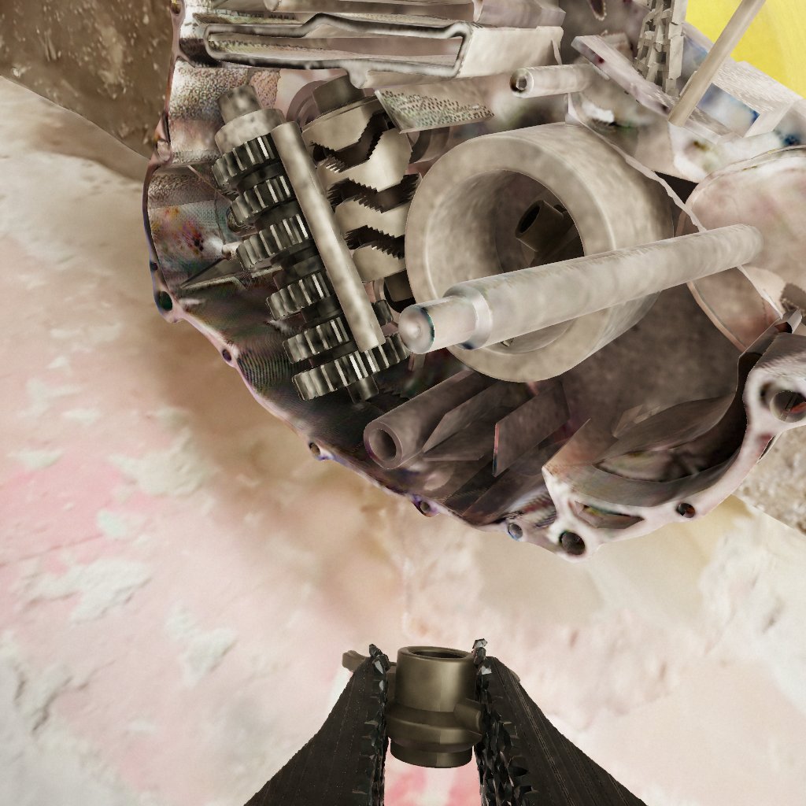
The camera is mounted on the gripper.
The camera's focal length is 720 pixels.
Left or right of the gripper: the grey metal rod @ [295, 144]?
Left.
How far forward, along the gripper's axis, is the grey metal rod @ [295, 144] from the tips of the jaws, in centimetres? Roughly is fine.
About 17 centimetres.
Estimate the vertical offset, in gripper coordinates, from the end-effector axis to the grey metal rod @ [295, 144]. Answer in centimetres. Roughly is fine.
Up by 9 centimetres.
